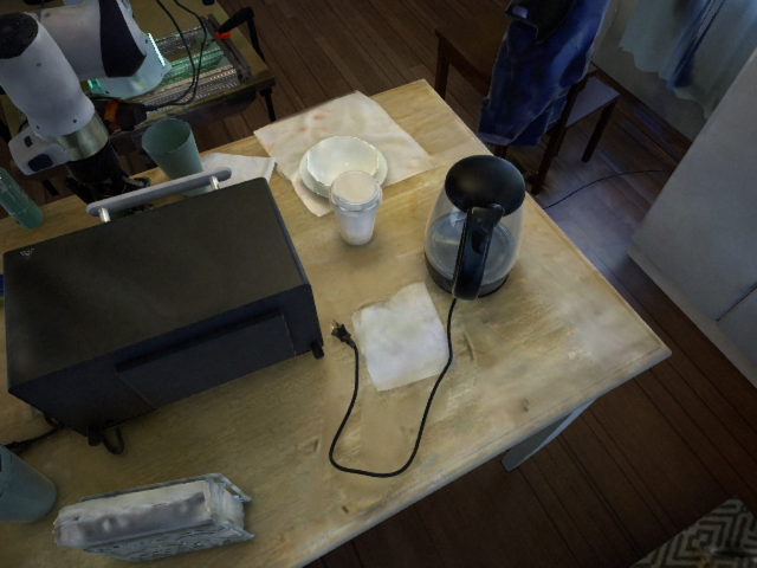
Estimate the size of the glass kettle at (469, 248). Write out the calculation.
Real span ~ 21.3 cm
Opposite edges: (457, 299), (493, 156)
Apparent span = sqrt((493 - 457)**2 + (299 - 156)**2) = 147 px
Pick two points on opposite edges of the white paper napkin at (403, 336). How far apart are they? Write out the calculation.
Real span ~ 14.0 cm
Opposite edges: (361, 352), (441, 322)
Apparent span = sqrt((441 - 361)**2 + (352 - 322)**2) = 85 px
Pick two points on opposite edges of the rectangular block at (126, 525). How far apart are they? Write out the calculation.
Real span ~ 21.5 cm
Opposite edges: (54, 539), (243, 504)
Apparent span = sqrt((243 - 54)**2 + (539 - 504)**2) = 192 px
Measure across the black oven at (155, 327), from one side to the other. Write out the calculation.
Real span ~ 29.7 cm
Opposite edges: (105, 198), (183, 399)
Apparent span = sqrt((183 - 105)**2 + (399 - 198)**2) = 216 px
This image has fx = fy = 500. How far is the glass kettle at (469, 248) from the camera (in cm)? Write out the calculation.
Distance = focal length * real span / apparent span = 500 * 21.3 / 147 = 72.4 cm
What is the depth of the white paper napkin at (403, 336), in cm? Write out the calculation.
Distance = focal length * real span / apparent span = 500 * 14.0 / 85 = 82.4 cm
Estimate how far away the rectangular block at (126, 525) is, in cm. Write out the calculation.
Distance = focal length * real span / apparent span = 500 * 21.5 / 192 = 56.0 cm
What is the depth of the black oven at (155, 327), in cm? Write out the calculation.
Distance = focal length * real span / apparent span = 500 * 29.7 / 216 = 68.8 cm
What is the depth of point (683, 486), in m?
1.542
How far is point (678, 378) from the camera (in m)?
1.730
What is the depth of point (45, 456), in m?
0.719
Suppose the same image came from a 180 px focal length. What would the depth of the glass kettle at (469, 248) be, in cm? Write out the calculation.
Distance = focal length * real span / apparent span = 180 * 21.3 / 147 = 26.1 cm
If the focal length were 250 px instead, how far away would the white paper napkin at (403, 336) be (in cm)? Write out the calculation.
Distance = focal length * real span / apparent span = 250 * 14.0 / 85 = 41.2 cm
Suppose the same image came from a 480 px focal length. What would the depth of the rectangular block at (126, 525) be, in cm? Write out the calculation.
Distance = focal length * real span / apparent span = 480 * 21.5 / 192 = 53.8 cm
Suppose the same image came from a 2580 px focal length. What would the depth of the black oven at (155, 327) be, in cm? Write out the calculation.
Distance = focal length * real span / apparent span = 2580 * 29.7 / 216 = 354.8 cm
